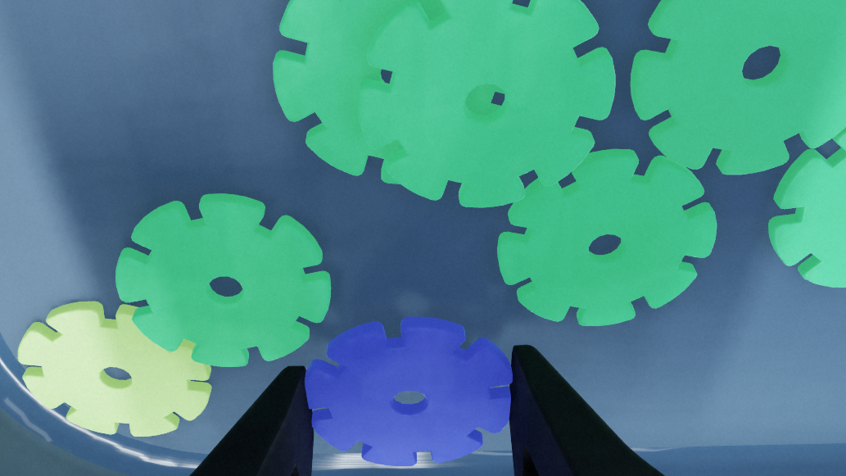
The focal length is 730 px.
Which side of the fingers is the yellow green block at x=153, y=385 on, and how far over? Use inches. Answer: It comes to 1.8 in to the left.
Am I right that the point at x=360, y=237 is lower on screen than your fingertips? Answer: No.
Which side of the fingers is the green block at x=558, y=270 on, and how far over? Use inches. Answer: It comes to 0.9 in to the right.
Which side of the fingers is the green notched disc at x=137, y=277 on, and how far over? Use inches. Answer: It comes to 1.6 in to the left.
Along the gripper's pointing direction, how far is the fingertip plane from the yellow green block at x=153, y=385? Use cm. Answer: 1.2 cm ahead.
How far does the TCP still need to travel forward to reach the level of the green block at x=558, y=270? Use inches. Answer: Estimated 0.4 in.
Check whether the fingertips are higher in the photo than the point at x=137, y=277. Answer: No.
